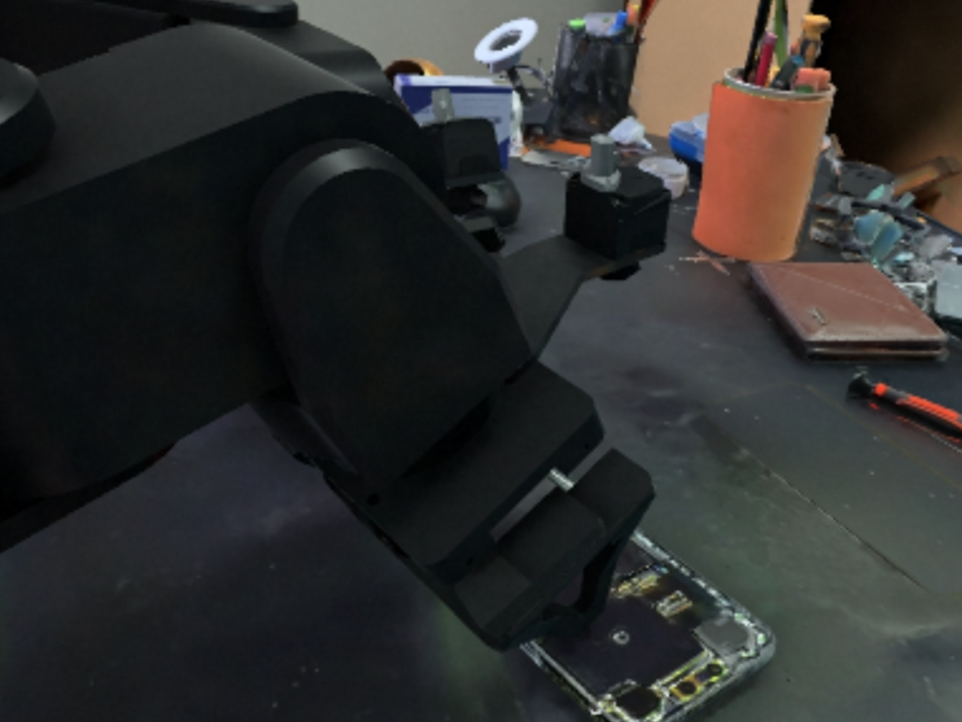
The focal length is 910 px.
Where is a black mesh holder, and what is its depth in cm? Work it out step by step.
Location: (594, 97)
Opposite edges: (553, 80), (640, 91)
Size in pixels = sqrt((640 - 553)^2 + (91 - 80)^2) = 88 px
Physical size: about 8.7 cm
Depth = focal length * physical size / size in pixels = 910 * 8.7 / 88 = 90.0 cm
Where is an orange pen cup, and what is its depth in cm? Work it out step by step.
Location: (768, 124)
Opposite edges: (738, 259), (773, 91)
Size in pixels = sqrt((773 - 738)^2 + (259 - 91)^2) = 172 px
Physical size: about 12.2 cm
Depth = focal length * physical size / size in pixels = 910 * 12.2 / 172 = 64.5 cm
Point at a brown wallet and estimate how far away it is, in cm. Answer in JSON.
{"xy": [844, 304], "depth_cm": 58.8}
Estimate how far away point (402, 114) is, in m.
0.190
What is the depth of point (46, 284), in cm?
15.7
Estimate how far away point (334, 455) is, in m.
0.232
